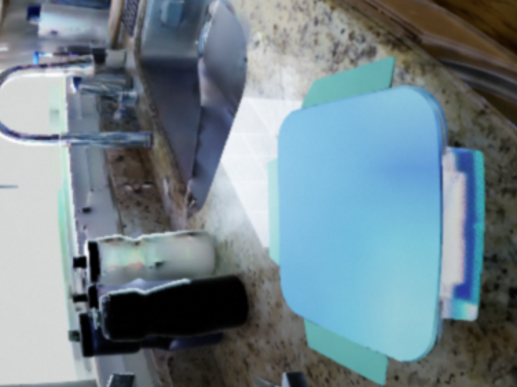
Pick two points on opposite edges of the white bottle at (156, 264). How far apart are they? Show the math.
Physical span ≈ 7.7 cm
Opposite edges: (154, 234), (158, 281)
Span in the image = √((158 − 154)² + (281 − 234)²) = 47 px
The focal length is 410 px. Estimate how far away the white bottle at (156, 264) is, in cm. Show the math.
Distance from the camera = focal length × physical span / span in the image = 410 × 7.7 / 47 = 67.2 cm
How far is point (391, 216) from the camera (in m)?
0.24
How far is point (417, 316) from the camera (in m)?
0.21
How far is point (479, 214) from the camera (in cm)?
17.8
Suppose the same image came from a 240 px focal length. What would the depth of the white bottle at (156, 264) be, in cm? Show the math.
Distance from the camera = focal length × physical span / span in the image = 240 × 7.7 / 47 = 39.3 cm
